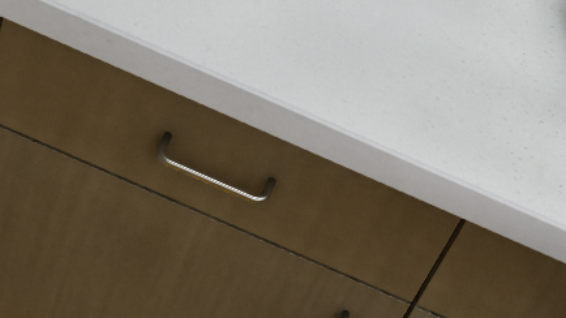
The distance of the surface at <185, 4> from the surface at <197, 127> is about 0.11 metres.
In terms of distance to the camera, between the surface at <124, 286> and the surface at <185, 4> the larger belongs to the surface at <124, 286>.
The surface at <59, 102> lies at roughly 1.54 metres from the camera.
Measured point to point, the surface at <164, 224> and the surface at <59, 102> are 0.16 metres apart.
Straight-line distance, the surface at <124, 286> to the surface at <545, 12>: 0.49 metres.
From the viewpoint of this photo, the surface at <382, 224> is 1.52 metres away.
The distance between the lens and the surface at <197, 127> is 1.51 metres.
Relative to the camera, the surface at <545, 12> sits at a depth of 1.60 metres.
